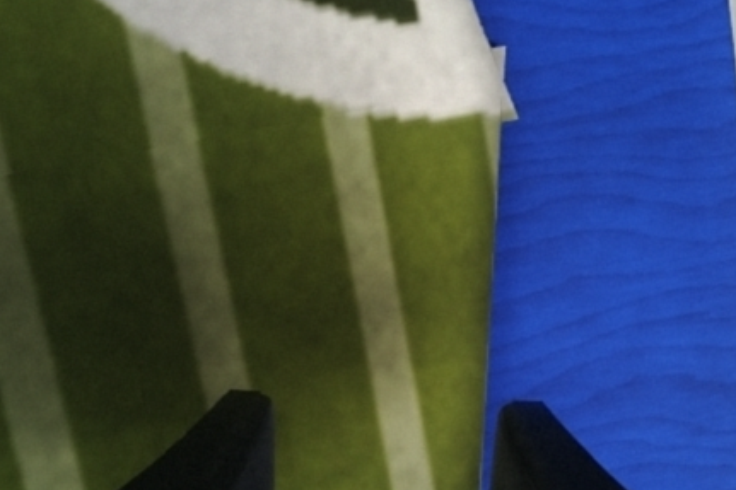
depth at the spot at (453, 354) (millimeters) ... 155
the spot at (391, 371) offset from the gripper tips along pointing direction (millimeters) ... 28
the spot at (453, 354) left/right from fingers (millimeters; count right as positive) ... +11
